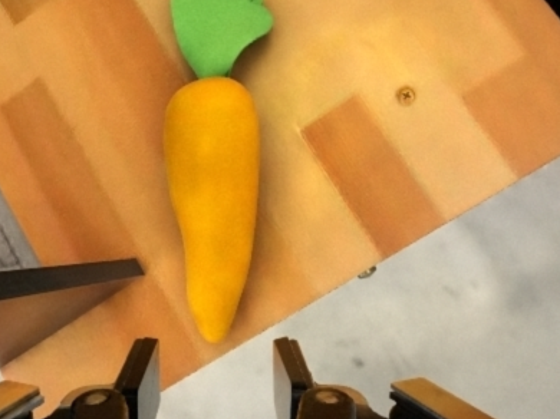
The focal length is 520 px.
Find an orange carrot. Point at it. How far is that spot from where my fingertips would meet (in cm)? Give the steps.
Where the fingertips would meet: pixel (216, 364), depth ≈ 16.0 cm
Orange carrot: pixel (207, 164), depth ≈ 19.8 cm
Ahead = object depth − fingertip depth = 19.8 − 16.0 = 3.8 cm
Right of the fingertips ≈ -0.4 cm
Down from the fingertips ≈ -6.6 cm
Distance = √(ahead² + right² + down²) = √(3.8² + (-0.4)² + (-6.6)²) = 7.6 cm
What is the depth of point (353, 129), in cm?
22.0
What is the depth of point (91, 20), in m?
0.255
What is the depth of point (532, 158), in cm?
20.2
